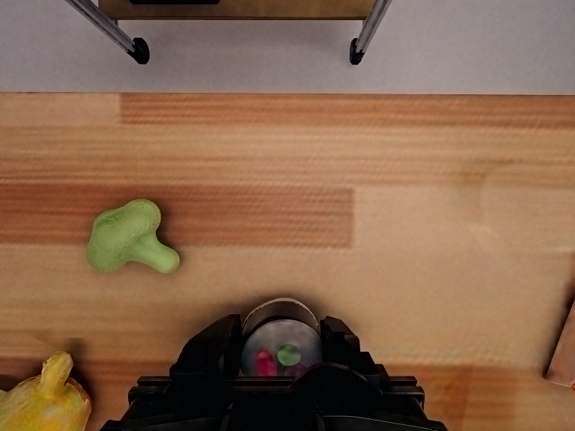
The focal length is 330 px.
The surface at (x=470, y=399): more than 9.8 cm from the lens or not?
A) Yes
B) No

A

What distance separates the green broccoli at (x=129, y=238) from the camera?
A) 30.0 cm
B) 14.4 cm
C) 6.9 cm
D) 62.3 cm

B

Out of the surface at (x=64, y=241) and the surface at (x=167, y=411), which is closer in?
A) the surface at (x=64, y=241)
B) the surface at (x=167, y=411)

B

Quick sanity check: the surface at (x=333, y=106) more than 7.4 cm out from the camera?
A) Yes
B) No

A

